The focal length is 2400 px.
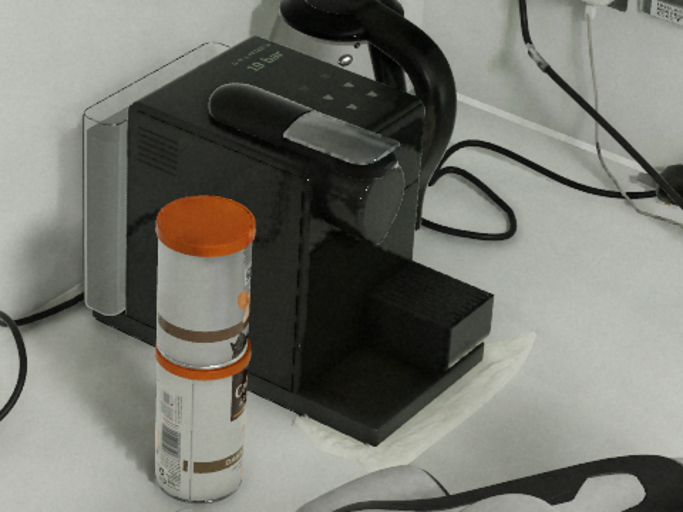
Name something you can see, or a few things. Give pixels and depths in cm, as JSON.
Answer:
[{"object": "canister lid", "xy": [222, 374], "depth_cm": 187.8}, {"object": "silver tall can", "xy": [184, 435], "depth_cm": 190.9}, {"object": "orange lidded canister", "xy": [208, 317], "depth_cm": 184.8}, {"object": "water tank", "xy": [103, 189], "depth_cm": 206.0}]

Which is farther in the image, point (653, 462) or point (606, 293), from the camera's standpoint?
point (606, 293)

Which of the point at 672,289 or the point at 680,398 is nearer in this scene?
the point at 680,398

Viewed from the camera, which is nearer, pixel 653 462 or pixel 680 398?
pixel 653 462

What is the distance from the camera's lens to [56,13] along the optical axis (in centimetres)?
203.2

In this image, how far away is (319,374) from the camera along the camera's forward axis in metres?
2.064

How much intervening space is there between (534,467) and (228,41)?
52.7cm

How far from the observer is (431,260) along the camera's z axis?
228.0 centimetres

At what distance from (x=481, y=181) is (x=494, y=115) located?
140 mm

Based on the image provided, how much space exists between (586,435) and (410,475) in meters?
0.517

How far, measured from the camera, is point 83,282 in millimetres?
2130

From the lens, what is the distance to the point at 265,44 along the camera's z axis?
83.42 inches

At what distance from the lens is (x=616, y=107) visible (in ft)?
8.009

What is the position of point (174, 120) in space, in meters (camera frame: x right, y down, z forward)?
(-0.139, -0.113, 1.997)

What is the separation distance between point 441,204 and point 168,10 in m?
0.370

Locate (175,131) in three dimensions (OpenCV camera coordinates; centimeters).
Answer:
(-13.8, -10.4, 199.9)

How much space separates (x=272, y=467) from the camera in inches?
78.45

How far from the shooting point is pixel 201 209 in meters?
1.857
